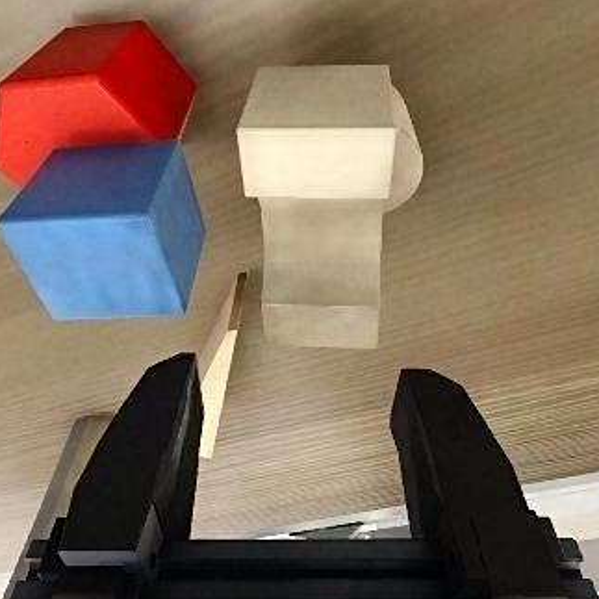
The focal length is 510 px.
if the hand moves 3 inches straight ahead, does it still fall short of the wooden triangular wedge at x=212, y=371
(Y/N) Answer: N
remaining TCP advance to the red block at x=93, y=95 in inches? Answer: 1.1 inches
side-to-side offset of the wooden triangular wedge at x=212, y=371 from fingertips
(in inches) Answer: left by 1.2 inches
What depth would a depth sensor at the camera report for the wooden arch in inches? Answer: 3.8 inches
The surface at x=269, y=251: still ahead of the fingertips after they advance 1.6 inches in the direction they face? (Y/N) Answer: N
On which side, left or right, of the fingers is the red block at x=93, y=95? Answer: left
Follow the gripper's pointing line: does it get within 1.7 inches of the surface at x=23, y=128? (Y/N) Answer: N
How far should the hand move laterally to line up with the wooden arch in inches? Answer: right by 0.1 inches
